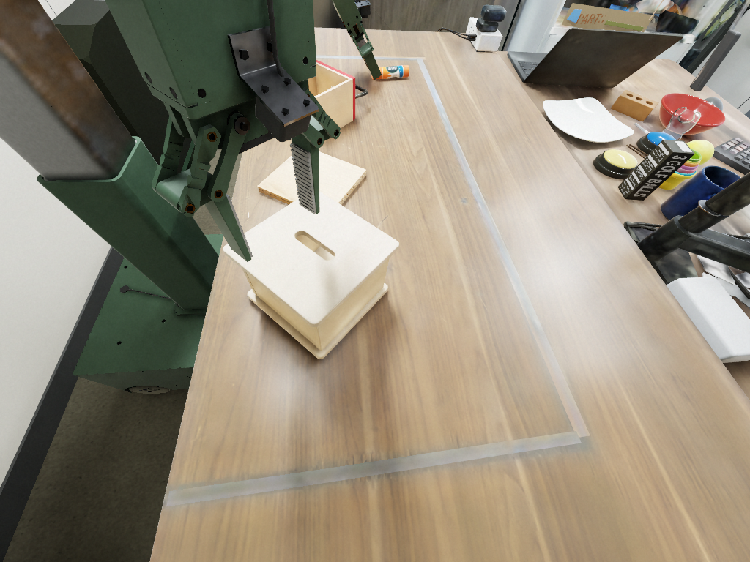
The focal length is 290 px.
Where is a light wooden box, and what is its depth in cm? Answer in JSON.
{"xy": [314, 302], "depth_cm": 30.5}
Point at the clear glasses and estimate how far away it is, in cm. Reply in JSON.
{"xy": [689, 119], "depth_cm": 76.8}
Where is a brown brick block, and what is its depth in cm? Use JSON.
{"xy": [625, 102], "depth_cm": 87.0}
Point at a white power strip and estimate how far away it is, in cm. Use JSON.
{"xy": [483, 40], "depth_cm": 91.8}
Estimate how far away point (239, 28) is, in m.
0.146
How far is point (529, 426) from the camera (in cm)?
36.2
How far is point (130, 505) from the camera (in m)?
0.969
